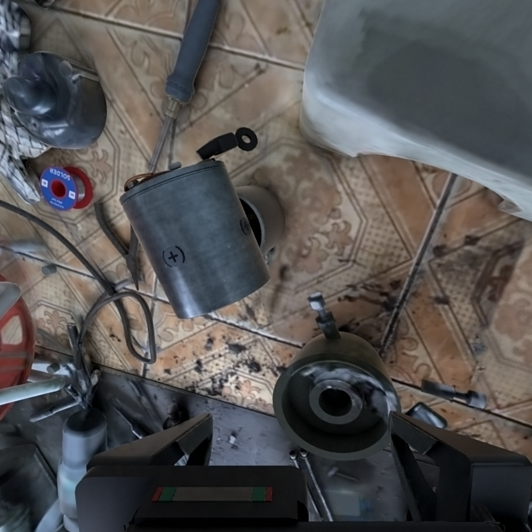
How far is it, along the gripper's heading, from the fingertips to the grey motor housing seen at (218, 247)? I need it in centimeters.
7.1 cm
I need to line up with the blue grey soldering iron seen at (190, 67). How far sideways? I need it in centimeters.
left 10.7 cm
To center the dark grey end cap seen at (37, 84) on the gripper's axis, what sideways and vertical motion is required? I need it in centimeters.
left 26.2 cm, up 24.9 cm
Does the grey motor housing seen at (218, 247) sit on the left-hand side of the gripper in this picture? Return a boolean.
true
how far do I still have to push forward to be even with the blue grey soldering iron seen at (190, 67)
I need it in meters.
0.199 m
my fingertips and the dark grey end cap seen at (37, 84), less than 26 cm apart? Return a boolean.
false
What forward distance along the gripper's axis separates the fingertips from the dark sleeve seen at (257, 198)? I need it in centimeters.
16.0 cm
